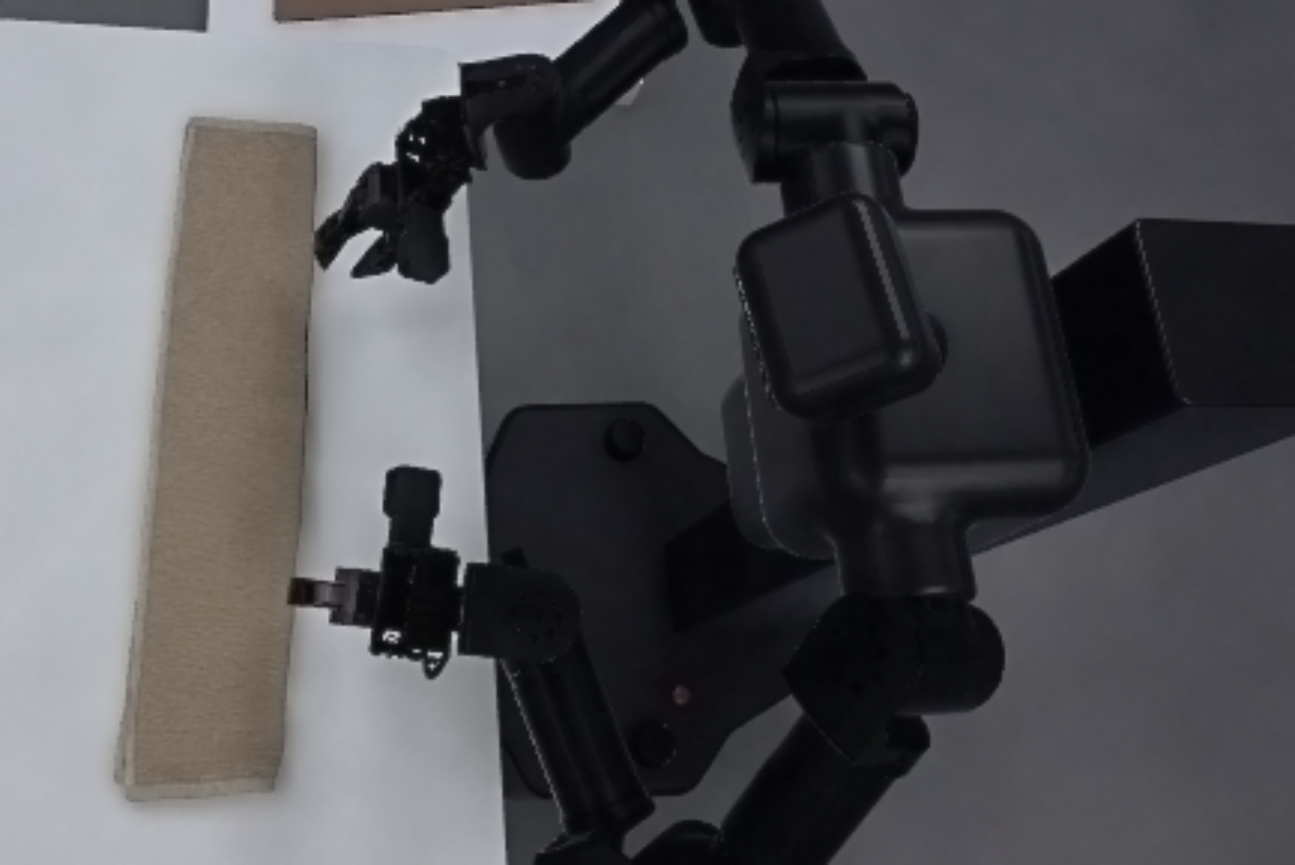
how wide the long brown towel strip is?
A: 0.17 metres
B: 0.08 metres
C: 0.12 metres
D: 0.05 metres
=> A
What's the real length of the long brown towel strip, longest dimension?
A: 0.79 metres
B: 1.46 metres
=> A
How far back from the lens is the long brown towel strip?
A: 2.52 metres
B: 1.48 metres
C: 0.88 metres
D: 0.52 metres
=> B
